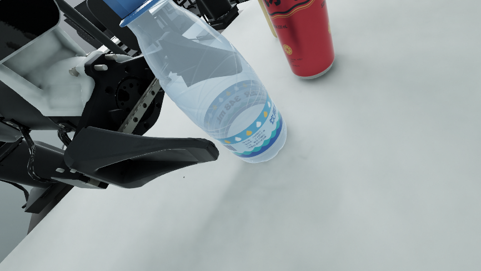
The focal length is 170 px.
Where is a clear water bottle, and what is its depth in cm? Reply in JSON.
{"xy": [201, 75], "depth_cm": 9.8}
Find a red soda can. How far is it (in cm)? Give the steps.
Pixel: (304, 31)
Edge pixels: (266, 11), (325, 1)
Apparent span = √((325 − 266)² + (11 − 1)²) = 60 px
Physical span ≈ 5.6 cm
Depth = focal length × physical span / apparent span = 170 × 5.6 / 60 = 15.9 cm
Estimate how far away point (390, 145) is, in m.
0.135
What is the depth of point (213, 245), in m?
0.150
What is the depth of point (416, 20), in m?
0.197
